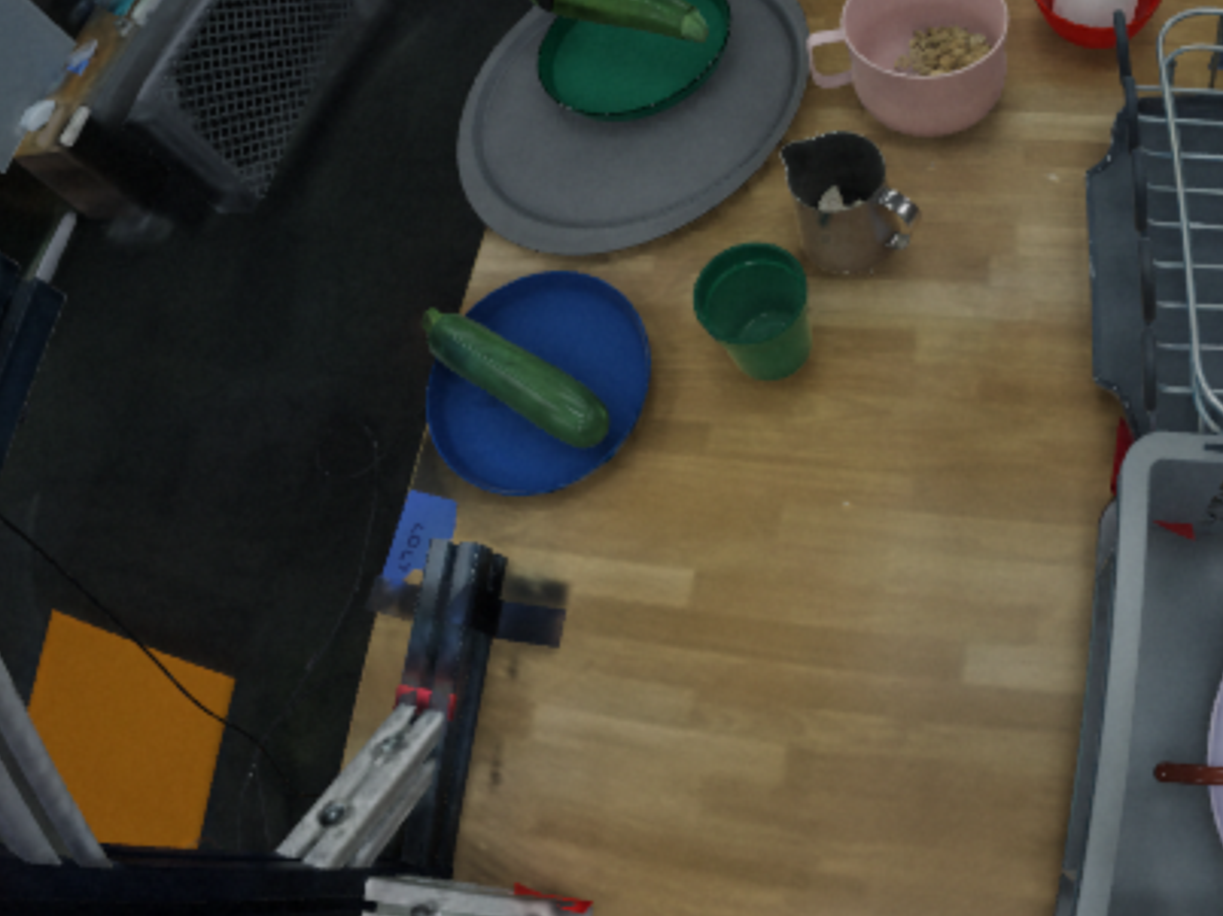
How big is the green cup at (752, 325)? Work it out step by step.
Real size ≈ 9.1 cm
Edges: (752, 244), (752, 377)
Size in the image = 377 − 244 = 133 px
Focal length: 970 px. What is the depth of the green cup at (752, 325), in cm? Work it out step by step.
Distance from the camera = focal length × real size ÷ size in the image = 970 × 9.1 ÷ 133 = 66.4 cm
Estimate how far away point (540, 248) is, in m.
0.776
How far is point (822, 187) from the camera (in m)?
0.709
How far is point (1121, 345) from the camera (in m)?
0.603
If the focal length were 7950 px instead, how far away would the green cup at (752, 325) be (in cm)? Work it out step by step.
Distance from the camera = focal length × real size ÷ size in the image = 7950 × 9.1 ÷ 133 = 543.9 cm
